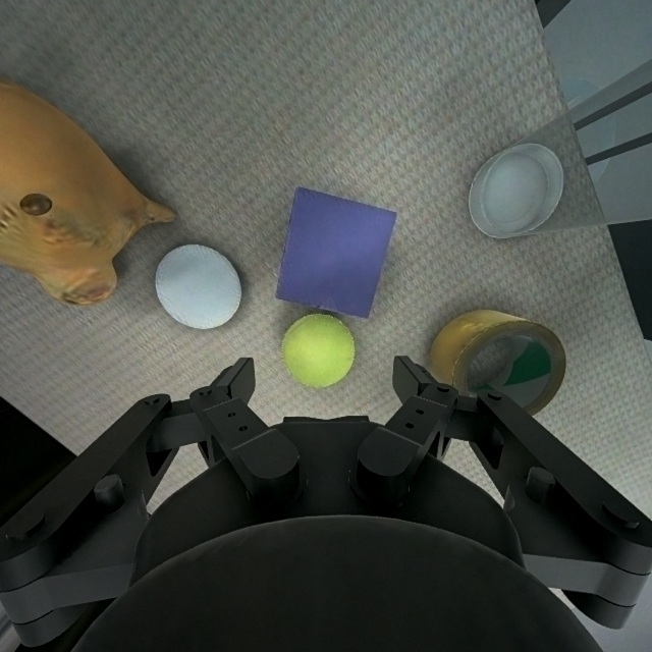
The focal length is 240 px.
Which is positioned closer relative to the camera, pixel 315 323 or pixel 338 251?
pixel 338 251

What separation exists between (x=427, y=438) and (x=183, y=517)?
6.2 cm

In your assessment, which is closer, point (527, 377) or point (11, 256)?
point (11, 256)

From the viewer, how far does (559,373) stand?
8.59 inches

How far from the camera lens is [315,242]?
16.1 cm

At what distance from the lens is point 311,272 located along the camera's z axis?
16.7 centimetres

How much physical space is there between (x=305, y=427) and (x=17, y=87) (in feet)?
0.825

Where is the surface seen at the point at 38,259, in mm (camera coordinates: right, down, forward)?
(-184, -43, 154)

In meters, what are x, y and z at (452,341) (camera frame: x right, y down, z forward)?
(0.119, 0.015, 0.227)

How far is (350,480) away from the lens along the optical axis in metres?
0.061

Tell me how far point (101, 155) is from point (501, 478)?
0.940 ft

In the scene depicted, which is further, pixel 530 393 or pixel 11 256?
pixel 530 393

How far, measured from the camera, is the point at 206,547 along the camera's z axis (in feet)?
0.089

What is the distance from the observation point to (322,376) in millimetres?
197

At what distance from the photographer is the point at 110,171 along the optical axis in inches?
6.67

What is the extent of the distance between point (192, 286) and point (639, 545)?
0.266 m

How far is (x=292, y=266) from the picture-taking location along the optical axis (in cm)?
16.5
